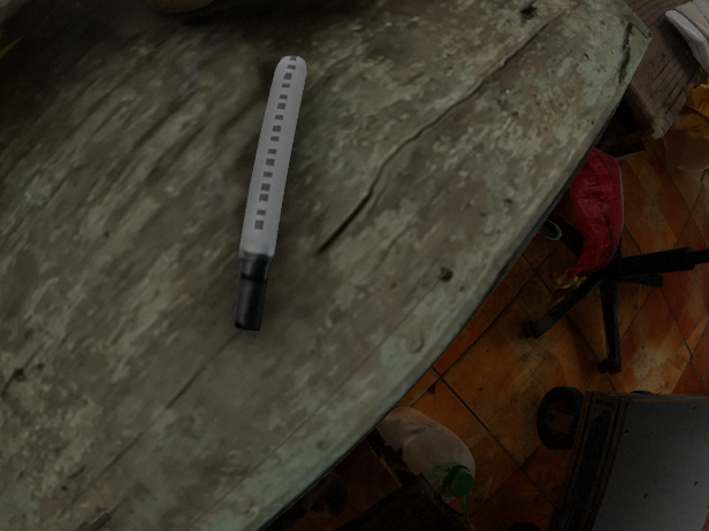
Distance of the black swivel chair at (641, 263) from the lens in cm? A rough figure will do. Answer: 83
Depth of the red bag at (588, 208) from the viewer in cm? A rough figure will do. Answer: 87
Now determine: pixel (556, 416) or pixel (566, 486), which is farther from the camera? Answer: pixel (556, 416)
Could you estimate how far pixel (607, 285) is from the camera in cm? A rough figure will do. Answer: 96
Next: pixel (604, 305) or pixel (672, 472), which is closer to the camera? Answer: pixel (672, 472)
Tell me how far into the scene pixel (665, 437) sits, measured from the camera. I need it in cm. A rough figure will do. Answer: 62
Calculate the distance from the red bag at (588, 208) to the black swivel chair at (641, 263). I need it in cm. A rough figure will do. Answer: 20
